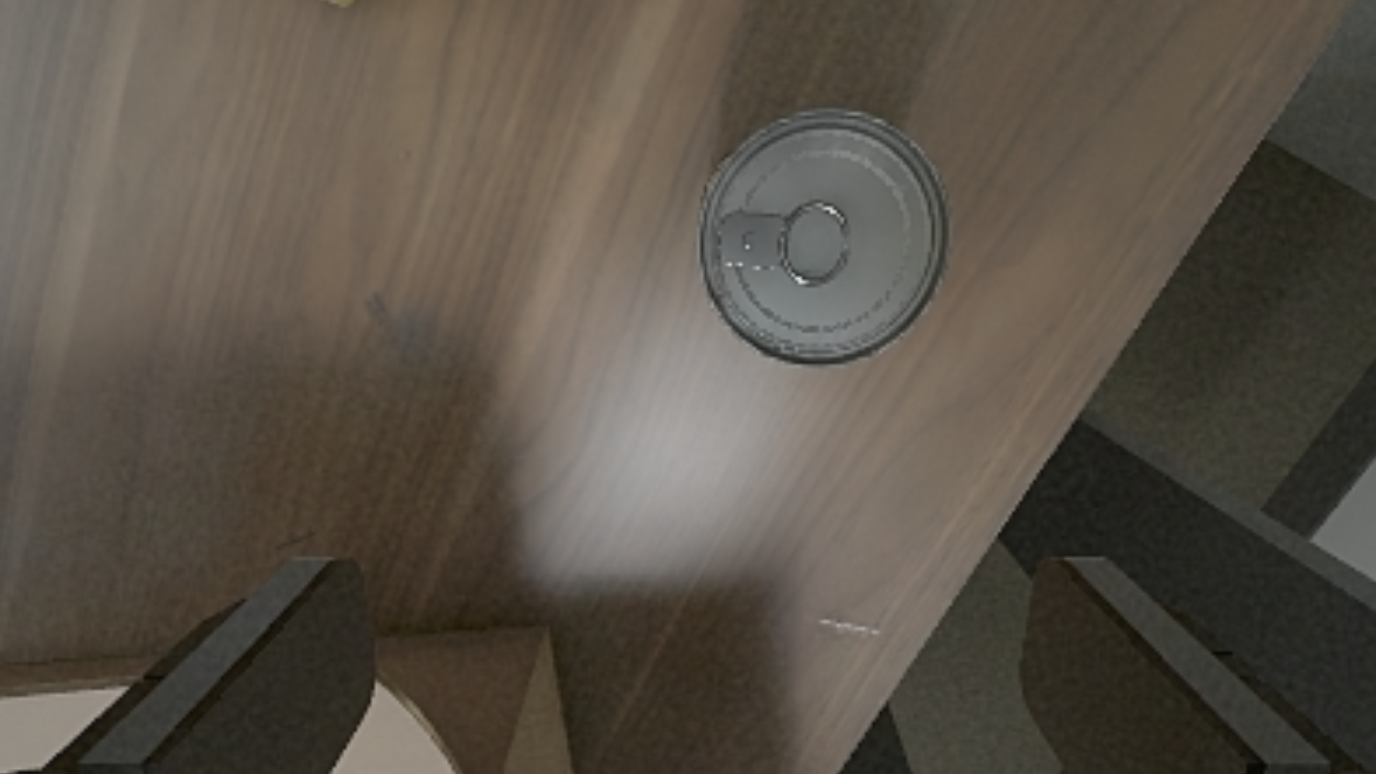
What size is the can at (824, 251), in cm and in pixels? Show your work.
Physical size ~ 6.6 cm
Edges: (824, 108), (824, 366)
Size in the image = 366 - 108 = 258 px
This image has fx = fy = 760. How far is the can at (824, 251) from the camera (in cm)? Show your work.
Depth = focal length * physical size / size in the image = 760 * 6.6 / 258 = 19.4 cm
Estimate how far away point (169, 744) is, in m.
0.062
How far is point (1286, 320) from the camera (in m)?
1.168
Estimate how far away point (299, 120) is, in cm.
28.5
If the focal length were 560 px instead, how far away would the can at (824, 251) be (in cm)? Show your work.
Depth = focal length * physical size / size in the image = 560 * 6.6 / 258 = 14.3 cm
